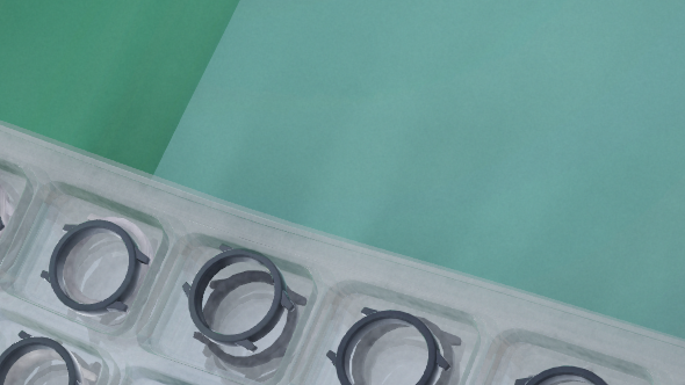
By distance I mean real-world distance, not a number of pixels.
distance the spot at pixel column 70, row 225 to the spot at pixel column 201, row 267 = 82 millimetres
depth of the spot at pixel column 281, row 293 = 1061 millimetres
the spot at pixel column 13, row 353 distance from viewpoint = 1100 millimetres
